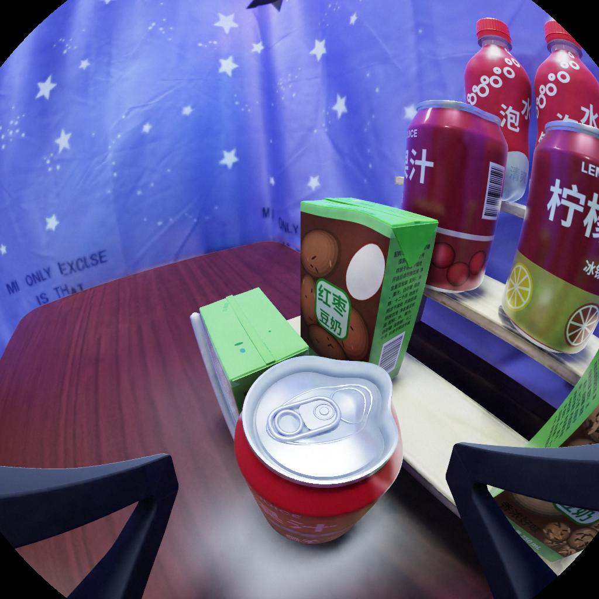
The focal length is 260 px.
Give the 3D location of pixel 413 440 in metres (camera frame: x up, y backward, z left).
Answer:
(-0.078, -0.121, -0.063)

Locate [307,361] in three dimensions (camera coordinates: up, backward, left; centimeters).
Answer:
(-2.5, -10.2, -0.3)

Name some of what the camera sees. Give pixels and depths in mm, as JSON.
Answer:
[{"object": "red can", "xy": [325, 462], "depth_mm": 66}, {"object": "green drink carton", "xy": [382, 258], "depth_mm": 103}]

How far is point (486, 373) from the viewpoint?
228 millimetres

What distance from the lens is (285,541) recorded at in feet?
0.37

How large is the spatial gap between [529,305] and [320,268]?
114 millimetres

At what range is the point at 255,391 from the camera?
0.09m

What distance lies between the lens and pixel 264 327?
0.13 m

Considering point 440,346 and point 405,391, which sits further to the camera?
point 440,346

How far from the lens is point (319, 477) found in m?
0.06

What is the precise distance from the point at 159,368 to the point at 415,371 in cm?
24.3

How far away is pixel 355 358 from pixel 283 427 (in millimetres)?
69

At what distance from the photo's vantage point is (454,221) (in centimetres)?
11.9

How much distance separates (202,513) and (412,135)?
26.9cm

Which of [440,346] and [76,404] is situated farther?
[440,346]

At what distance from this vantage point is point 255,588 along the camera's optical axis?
0.08m

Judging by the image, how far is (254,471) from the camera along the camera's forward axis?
69 mm

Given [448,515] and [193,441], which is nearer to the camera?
[448,515]
